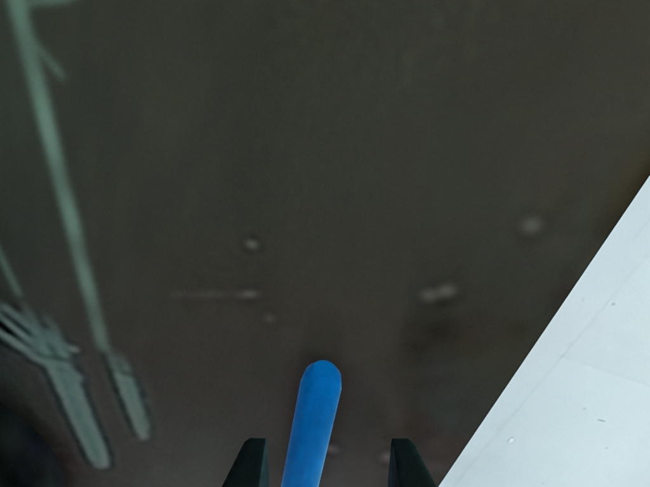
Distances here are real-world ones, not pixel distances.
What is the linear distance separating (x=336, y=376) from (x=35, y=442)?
0.197 ft

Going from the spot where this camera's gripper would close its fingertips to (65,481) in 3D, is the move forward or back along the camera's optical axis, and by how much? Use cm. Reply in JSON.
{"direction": "forward", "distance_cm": 2.0}

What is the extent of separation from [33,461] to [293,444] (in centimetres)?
4.8

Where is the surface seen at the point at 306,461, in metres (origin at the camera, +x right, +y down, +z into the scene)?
(-0.003, 0.037, 0.126)

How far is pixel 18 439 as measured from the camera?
0.133 metres

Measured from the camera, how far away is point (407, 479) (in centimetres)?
10.9

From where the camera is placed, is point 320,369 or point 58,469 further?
point 58,469

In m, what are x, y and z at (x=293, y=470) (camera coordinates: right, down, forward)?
(-0.005, 0.039, 0.129)

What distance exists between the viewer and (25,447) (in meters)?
0.134

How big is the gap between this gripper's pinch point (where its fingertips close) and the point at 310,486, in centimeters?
0.9

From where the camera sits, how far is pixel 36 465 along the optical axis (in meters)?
0.135

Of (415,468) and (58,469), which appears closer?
(415,468)

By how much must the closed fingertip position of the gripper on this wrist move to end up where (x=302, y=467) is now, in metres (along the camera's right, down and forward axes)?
(-0.004, 0.002, 0.002)

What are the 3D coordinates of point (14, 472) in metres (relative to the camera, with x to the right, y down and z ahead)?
(-0.054, 0.040, 0.129)

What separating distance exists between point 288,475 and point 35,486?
46 mm

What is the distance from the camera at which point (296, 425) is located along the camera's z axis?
0.123m

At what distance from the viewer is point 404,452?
11.6cm

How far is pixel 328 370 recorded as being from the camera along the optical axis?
0.384 ft

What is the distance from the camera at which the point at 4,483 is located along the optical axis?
0.127m

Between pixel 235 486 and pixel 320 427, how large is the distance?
0.019 m

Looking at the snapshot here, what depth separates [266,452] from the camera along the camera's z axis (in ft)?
0.398
